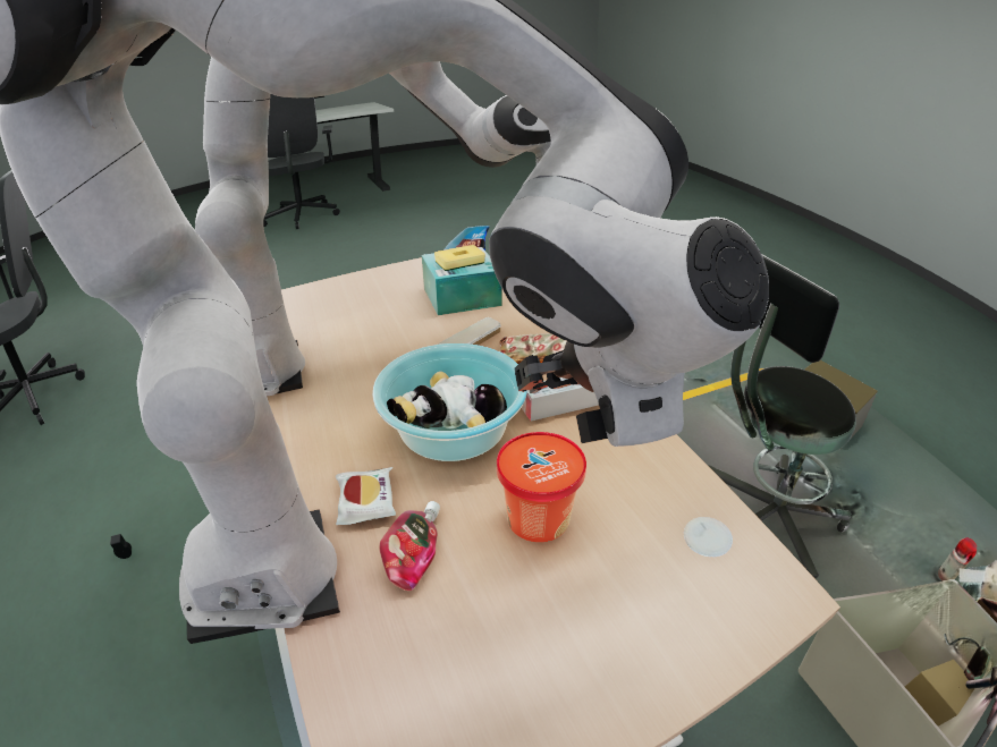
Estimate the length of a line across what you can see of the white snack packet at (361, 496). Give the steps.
Physical size ≈ 7.5 cm
Edge pixels: (339, 499), (391, 493)
Apparent size = √((391 - 339)² + (499 - 493)²) = 52 px
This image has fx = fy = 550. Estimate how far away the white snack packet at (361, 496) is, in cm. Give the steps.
Depth = focal length · physical size / apparent size = 550 · 7.5 / 52 = 79.3 cm
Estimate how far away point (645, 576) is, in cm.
66.8
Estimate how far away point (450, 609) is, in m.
0.630
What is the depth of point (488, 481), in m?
0.808
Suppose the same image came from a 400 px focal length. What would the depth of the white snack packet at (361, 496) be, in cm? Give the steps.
Depth = focal length · physical size / apparent size = 400 · 7.5 / 52 = 57.7 cm
